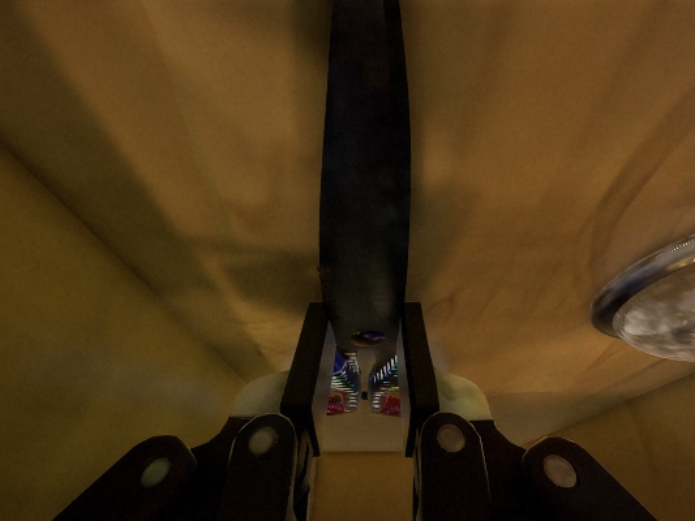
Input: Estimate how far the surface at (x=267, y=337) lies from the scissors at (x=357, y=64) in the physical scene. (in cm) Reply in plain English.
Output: The scissors at (x=357, y=64) and the surface at (x=267, y=337) are 11.8 cm apart.
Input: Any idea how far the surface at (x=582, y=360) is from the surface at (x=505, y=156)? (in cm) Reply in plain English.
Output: The 3D distance between the surface at (x=582, y=360) and the surface at (x=505, y=156) comes to 13.4 cm.
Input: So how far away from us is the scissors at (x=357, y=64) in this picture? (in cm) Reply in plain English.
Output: Seen from the camera, the scissors at (x=357, y=64) lie at a depth of 3.8 cm.
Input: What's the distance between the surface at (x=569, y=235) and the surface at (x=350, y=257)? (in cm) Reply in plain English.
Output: The actual distance between the surface at (x=569, y=235) and the surface at (x=350, y=257) is close to 5.8 cm.
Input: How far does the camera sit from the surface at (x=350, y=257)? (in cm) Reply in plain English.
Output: As far as I can tell, the surface at (x=350, y=257) is 6.8 cm from the camera.
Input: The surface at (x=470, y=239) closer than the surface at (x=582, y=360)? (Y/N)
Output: Y.
